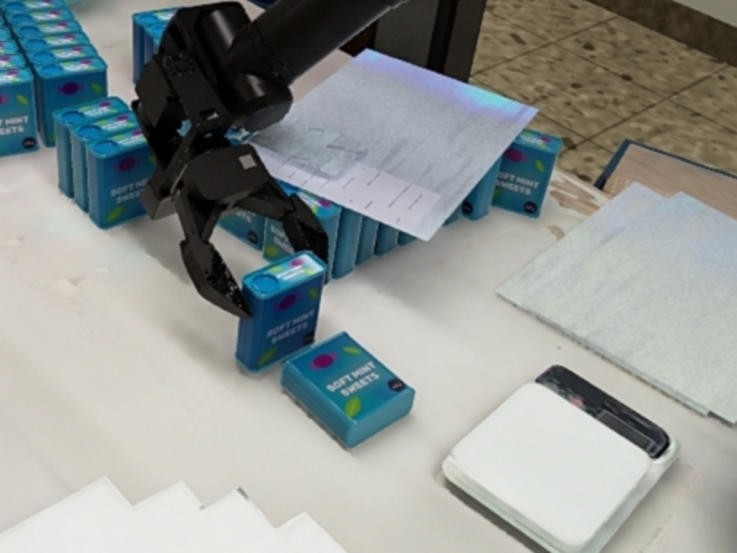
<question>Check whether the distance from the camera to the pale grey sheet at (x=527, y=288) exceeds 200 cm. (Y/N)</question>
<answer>N</answer>
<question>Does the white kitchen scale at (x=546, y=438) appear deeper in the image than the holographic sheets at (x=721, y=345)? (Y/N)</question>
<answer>N</answer>
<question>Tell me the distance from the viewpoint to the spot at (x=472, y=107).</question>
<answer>126.7 cm</answer>
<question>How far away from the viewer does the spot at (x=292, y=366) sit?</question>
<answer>96.4 cm</answer>
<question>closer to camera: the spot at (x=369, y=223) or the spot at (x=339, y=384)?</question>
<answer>the spot at (x=339, y=384)</answer>
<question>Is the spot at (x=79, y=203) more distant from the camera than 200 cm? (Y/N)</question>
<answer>N</answer>
